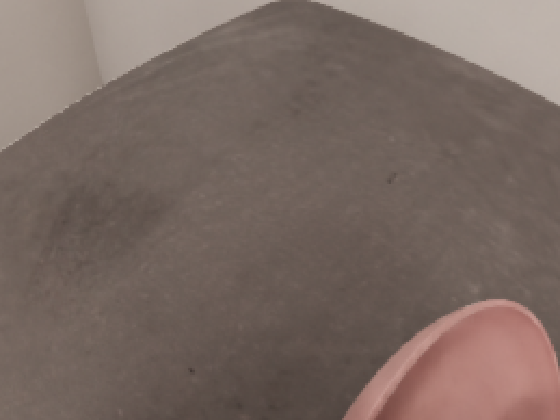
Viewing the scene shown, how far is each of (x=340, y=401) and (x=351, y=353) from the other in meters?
0.036

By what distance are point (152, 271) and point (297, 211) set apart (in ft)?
0.419

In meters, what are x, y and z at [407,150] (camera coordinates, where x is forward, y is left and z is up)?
(0.466, -0.123, 0.059)

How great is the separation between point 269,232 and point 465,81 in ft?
1.122

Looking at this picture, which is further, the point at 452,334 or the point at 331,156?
the point at 331,156

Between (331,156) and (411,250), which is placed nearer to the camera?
(411,250)

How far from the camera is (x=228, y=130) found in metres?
0.480

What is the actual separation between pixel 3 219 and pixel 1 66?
2.780 feet

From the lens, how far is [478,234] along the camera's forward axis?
1.292 ft

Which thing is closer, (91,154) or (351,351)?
(351,351)

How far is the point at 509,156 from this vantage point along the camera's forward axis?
18.39 inches

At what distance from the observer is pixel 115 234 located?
15.32 inches

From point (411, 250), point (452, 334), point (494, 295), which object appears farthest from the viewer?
point (411, 250)

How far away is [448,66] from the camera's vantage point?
58.7cm

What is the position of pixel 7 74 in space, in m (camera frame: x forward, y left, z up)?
(1.065, 0.667, 0.350)

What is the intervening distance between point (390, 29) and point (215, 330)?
0.506m

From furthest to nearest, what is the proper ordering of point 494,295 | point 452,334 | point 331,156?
1. point 331,156
2. point 494,295
3. point 452,334

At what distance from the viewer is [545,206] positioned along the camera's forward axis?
420 millimetres

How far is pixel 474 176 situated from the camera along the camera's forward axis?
1.457 ft

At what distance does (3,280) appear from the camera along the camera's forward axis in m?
0.357

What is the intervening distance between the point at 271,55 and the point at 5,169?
0.332 meters

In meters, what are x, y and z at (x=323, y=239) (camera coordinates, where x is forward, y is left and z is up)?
(0.388, -0.034, -0.023)

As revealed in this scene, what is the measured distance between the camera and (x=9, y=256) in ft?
1.224
